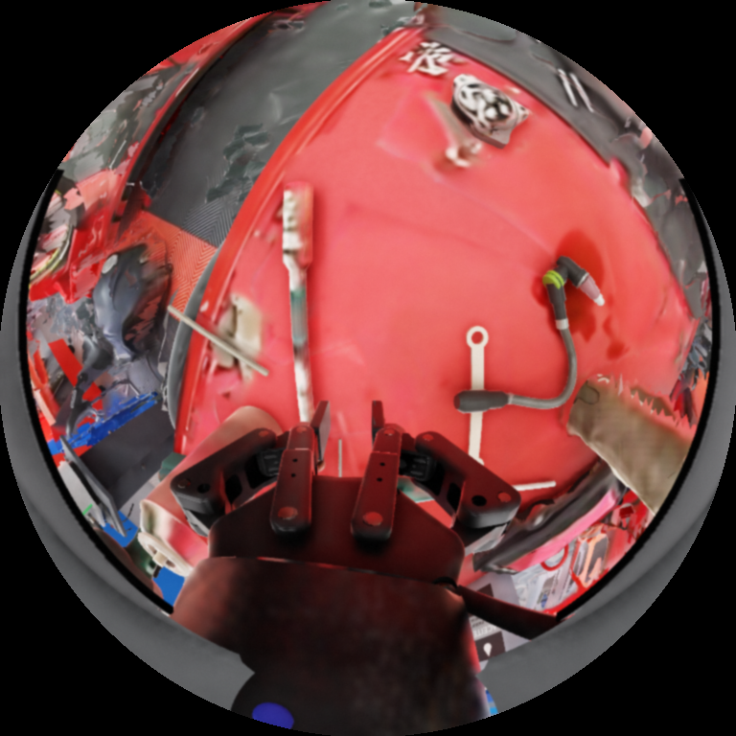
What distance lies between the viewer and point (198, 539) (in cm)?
10.0

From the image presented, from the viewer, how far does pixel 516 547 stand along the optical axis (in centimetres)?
23.8

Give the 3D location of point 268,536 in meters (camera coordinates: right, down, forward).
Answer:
(-0.030, 0.051, 0.062)

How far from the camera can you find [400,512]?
0.075 m

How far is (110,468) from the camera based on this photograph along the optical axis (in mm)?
374

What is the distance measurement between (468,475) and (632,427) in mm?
180

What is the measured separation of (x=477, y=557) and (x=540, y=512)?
10.1cm

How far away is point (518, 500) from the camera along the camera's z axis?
71 millimetres

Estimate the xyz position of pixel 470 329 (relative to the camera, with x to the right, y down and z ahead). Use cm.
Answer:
(8.2, -3.1, 19.2)

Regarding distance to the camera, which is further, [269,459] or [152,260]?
[152,260]

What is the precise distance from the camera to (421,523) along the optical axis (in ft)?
0.229

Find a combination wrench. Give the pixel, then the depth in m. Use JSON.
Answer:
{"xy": [474, 365], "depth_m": 0.199}

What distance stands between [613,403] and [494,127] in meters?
0.262

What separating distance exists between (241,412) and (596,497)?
1.367 feet

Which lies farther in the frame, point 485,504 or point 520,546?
point 520,546

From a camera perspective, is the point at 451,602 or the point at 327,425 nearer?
the point at 451,602

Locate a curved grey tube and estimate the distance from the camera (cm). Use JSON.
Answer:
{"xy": [470, 398], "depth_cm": 18.7}

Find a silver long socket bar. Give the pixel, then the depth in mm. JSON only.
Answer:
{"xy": [297, 267], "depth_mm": 172}

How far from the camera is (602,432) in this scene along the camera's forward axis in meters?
0.152

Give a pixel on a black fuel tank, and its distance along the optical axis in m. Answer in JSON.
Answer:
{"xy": [129, 309], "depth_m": 0.612}

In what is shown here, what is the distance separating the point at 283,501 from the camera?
7.0 centimetres
